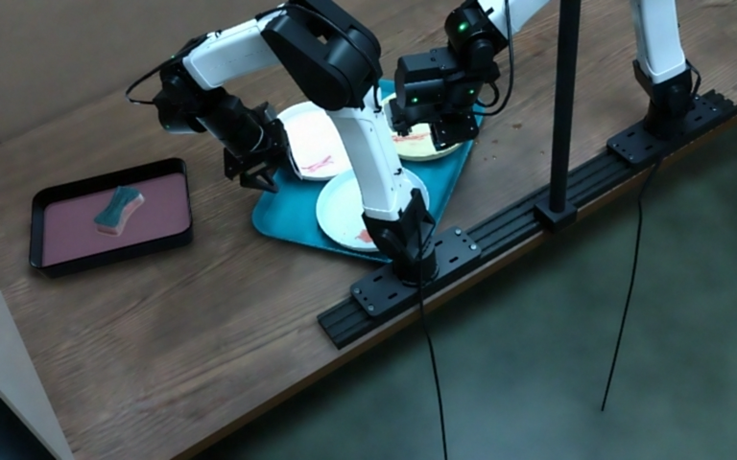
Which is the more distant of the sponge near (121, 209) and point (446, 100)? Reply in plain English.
That would be the sponge near (121, 209).
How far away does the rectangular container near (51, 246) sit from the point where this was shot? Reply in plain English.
Around 4.5 feet.
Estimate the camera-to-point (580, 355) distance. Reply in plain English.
Roughly 6.5 feet from the viewpoint.
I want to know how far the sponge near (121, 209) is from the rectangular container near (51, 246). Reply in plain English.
That's roughly 0.4 feet.
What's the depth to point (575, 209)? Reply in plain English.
About 4.1 feet from the camera.
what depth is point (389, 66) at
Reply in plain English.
Around 5.3 feet.
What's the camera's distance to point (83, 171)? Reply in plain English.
Maybe 4.9 feet.
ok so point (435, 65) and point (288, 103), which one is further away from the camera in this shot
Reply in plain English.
I think point (288, 103).
